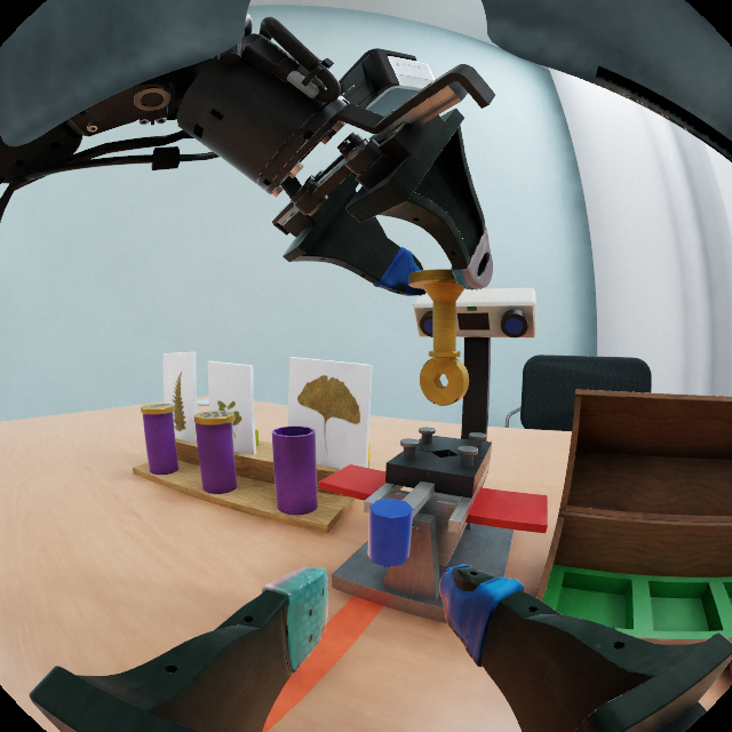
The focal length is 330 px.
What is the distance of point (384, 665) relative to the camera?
0.112 metres

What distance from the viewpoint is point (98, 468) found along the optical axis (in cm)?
31.1

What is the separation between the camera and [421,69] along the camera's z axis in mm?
135

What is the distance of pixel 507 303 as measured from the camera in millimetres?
241

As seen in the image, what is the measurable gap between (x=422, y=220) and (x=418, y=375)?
1.121m

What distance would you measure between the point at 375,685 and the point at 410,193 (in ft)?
0.638

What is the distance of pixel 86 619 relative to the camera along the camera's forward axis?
0.325 feet

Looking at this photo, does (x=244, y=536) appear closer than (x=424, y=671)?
No

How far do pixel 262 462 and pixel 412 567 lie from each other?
214 mm

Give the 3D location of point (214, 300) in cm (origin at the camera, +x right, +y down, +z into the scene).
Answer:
(-52.0, -22.6, 105.4)

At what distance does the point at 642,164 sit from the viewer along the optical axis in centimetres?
98.2

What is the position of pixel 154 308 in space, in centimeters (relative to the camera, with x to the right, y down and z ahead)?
(-74.4, -20.4, 100.7)

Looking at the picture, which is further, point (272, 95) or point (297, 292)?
point (297, 292)

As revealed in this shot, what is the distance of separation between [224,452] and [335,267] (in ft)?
3.121

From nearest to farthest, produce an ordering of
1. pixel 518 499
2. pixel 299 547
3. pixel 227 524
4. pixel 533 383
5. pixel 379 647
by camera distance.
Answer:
pixel 379 647 → pixel 518 499 → pixel 299 547 → pixel 227 524 → pixel 533 383

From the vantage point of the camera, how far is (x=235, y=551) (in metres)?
0.204

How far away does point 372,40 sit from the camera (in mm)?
1097
